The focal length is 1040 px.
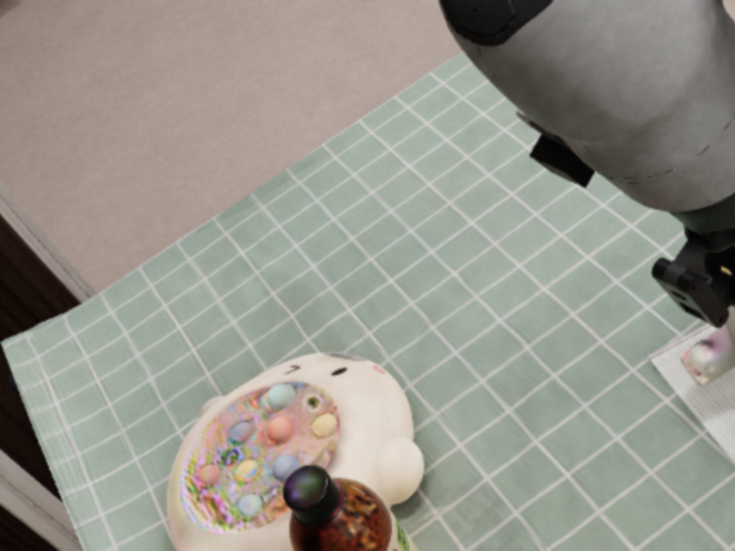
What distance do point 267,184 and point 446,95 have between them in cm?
21.5

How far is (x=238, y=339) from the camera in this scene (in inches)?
39.02

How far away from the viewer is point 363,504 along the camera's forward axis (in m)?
0.636

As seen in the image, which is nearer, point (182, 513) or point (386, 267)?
point (182, 513)

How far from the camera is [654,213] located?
2.975ft

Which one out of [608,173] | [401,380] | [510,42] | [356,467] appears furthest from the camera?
[401,380]

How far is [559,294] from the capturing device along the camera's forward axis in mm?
887

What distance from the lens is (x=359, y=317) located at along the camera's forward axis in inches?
37.51

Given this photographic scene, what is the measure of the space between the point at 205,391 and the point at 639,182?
0.585m

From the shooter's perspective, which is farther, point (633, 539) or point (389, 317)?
point (389, 317)

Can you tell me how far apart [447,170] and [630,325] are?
0.277 meters

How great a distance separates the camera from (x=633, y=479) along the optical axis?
0.755m

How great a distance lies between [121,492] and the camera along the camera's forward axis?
35.68 inches

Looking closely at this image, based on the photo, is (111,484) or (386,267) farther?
(386,267)

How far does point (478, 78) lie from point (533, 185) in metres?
0.187

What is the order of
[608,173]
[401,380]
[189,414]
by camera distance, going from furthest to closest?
[189,414]
[401,380]
[608,173]

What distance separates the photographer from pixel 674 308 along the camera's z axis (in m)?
0.837

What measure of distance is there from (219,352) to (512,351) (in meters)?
0.287

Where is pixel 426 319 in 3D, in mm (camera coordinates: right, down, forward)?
(52, 39, 923)

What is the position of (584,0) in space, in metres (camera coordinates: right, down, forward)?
(0.075, -0.095, 0.361)

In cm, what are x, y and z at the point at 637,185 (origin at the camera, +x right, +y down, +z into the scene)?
(12.2, -4.0, 46.9)

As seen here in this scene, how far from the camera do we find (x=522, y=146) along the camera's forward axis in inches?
40.25

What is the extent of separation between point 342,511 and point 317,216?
1.587 feet
